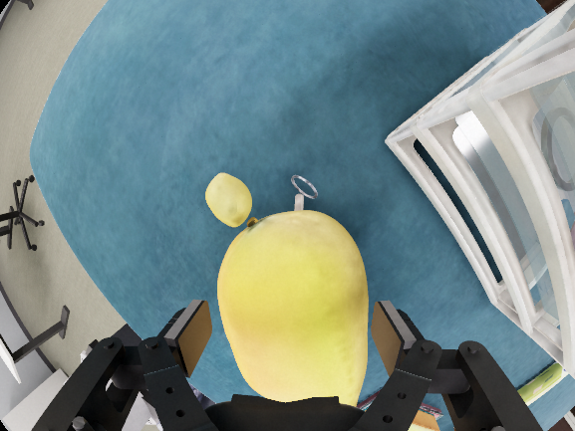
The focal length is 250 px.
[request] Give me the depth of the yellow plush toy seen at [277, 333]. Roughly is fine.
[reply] roughly 12 centimeters
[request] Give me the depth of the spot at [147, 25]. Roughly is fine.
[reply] roughly 19 centimeters
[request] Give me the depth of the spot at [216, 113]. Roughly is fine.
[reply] roughly 20 centimeters
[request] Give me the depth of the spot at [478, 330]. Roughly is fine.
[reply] roughly 20 centimeters
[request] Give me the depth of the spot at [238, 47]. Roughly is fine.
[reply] roughly 18 centimeters
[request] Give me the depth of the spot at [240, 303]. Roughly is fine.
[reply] roughly 12 centimeters
